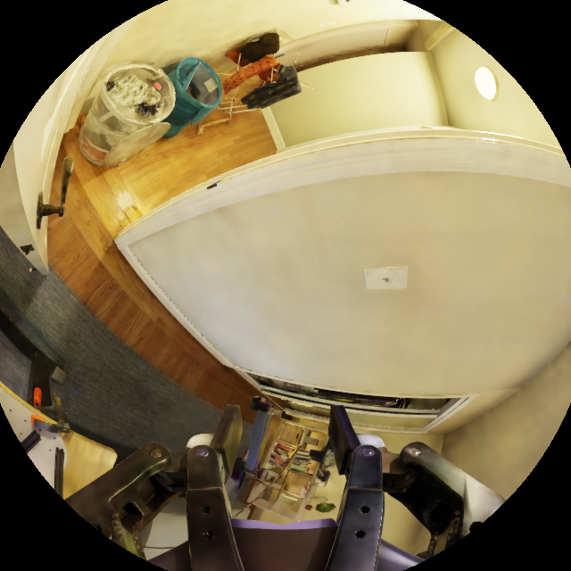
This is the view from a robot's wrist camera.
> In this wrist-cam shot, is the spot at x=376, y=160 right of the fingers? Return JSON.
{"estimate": true}
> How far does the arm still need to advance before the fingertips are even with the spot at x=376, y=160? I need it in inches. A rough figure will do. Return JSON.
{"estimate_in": 10}
